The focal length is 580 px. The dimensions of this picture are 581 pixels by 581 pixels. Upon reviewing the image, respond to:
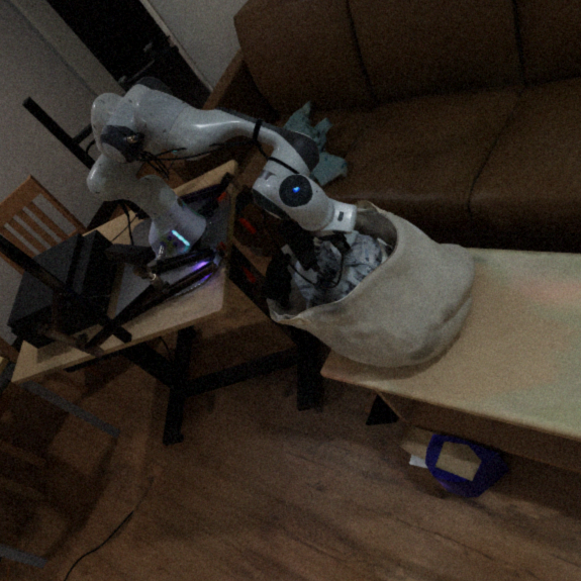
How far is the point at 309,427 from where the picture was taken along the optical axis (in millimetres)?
2263

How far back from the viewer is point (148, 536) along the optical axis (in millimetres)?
2346

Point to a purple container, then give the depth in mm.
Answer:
(434,451), 1805 mm

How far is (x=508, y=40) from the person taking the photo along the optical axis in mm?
2069

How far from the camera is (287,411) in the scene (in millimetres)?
2364

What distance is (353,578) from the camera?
1.83 meters

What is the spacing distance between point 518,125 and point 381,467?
47.31 inches

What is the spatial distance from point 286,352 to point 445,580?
107.1 cm

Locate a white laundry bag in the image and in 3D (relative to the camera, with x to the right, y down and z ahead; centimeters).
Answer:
(407, 327), at (28.8, 10.1, 149.1)

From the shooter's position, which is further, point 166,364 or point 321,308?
point 166,364

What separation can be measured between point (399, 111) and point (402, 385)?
1200mm

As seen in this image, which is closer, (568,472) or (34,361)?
(568,472)

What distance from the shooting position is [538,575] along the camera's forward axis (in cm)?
160.3

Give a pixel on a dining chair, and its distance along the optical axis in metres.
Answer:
(25, 191), 2.882 metres

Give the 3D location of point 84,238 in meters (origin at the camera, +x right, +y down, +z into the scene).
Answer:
(-0.771, -0.186, 2.141)

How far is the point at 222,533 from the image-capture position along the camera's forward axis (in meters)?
2.17

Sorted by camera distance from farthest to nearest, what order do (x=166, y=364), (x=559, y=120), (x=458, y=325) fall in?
(x=166, y=364), (x=559, y=120), (x=458, y=325)

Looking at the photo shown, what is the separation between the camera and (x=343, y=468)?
2088 mm

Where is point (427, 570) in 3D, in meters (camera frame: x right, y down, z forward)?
(0.420, 0.863, 1.743)

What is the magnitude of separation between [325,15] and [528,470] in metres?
1.79
